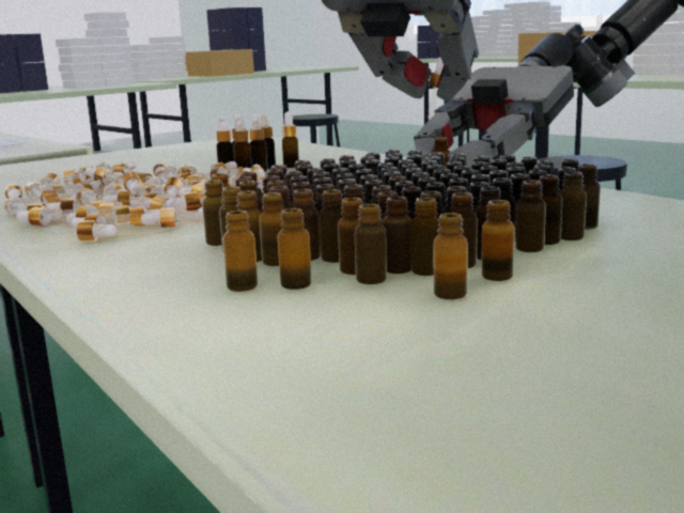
Roughly how far is the amber bottle at pixel (367, 246) from the surface at (355, 29) in the actual scene, in centimeters? Return JSON.
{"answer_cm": 33.7}

Roughly how far is the surface at (307, 251) from the surface at (88, 224) in the actual scene, in centimeters? Return JSON.
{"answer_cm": 27.0}

Roughly how far is the surface at (552, 212) from the surface at (525, 238) in the actual scene, in centimeters? Return JSON.
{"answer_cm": 3.7}

Roughly how far is the surface at (389, 20) from the surface at (449, 190) in the actual scene, in centimeters? Return JSON.
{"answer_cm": 21.6}

